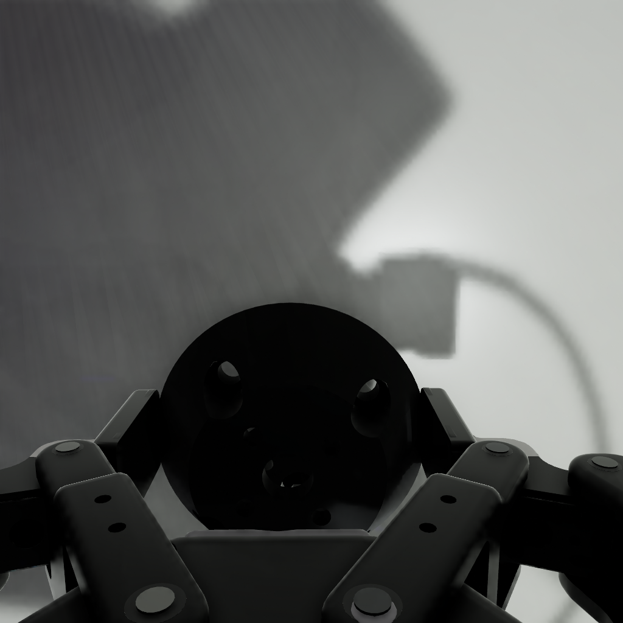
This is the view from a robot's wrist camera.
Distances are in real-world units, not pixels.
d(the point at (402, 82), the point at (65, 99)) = 10.9 cm.
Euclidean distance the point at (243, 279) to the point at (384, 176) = 5.9 cm.
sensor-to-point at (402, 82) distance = 19.5 cm.
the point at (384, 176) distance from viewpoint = 20.2 cm.
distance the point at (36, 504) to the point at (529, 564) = 9.3 cm.
